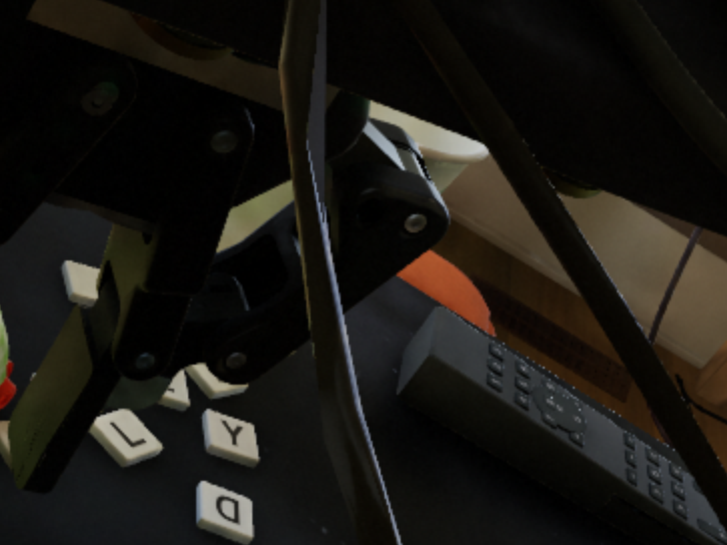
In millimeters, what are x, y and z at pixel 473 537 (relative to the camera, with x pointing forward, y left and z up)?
(625, -39, -95)

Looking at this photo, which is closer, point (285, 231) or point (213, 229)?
point (213, 229)

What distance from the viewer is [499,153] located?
0.210 metres

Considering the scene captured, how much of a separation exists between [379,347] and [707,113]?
18.72 inches

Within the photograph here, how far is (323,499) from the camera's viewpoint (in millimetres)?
593

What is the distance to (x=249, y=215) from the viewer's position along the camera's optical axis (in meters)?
0.604

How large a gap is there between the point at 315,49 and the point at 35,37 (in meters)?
0.132

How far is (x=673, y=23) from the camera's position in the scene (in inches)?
9.37

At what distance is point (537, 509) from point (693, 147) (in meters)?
0.443

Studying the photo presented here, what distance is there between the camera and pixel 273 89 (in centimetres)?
31.9

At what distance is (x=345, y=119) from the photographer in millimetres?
330

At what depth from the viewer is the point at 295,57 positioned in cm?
17.9

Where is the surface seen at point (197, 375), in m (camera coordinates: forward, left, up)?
(0.603, 0.057, -0.035)

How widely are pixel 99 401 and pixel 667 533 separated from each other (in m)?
0.373

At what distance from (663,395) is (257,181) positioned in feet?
0.418

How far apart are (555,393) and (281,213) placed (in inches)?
13.43

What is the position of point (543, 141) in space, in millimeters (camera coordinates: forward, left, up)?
(232, -24, 17)

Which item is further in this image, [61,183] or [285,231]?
[285,231]

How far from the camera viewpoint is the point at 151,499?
1.780 feet

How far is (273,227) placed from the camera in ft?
1.212
